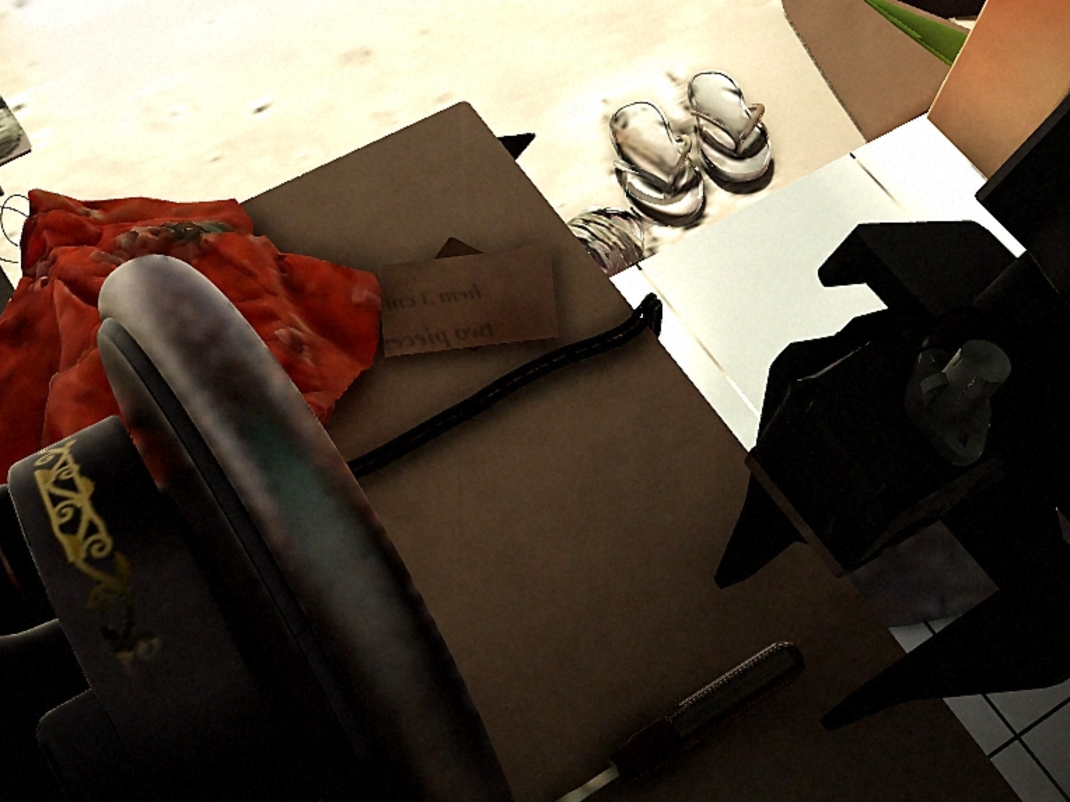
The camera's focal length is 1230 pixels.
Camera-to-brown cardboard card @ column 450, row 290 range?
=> approx. 42.6 centimetres
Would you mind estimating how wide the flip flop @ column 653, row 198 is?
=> approx. 8.7 centimetres
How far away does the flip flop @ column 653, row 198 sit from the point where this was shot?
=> approx. 150.2 centimetres
